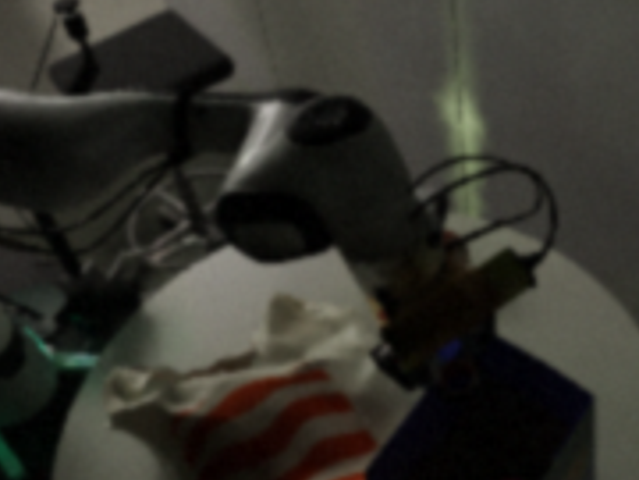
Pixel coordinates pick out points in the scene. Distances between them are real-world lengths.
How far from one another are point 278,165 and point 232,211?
6.2 centimetres

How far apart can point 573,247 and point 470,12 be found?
52.3cm

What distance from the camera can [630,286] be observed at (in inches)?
64.44

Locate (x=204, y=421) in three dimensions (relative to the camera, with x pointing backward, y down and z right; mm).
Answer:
(-1088, 243, -154)

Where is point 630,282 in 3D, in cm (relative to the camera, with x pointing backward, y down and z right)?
(-163.1, 8.8, 61.0)

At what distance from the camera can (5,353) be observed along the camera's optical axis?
128.4 centimetres

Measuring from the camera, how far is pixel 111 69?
246.9 centimetres

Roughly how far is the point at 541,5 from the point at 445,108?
0.484 m

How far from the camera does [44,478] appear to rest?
1290 mm

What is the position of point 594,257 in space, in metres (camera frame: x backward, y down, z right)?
(-1.697, 0.040, 0.561)

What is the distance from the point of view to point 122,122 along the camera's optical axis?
2.619ft

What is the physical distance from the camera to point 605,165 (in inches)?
60.05

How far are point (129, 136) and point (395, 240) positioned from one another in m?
0.284

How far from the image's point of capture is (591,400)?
35.53 inches

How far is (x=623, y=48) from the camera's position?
1.346 meters

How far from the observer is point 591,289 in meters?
1.307
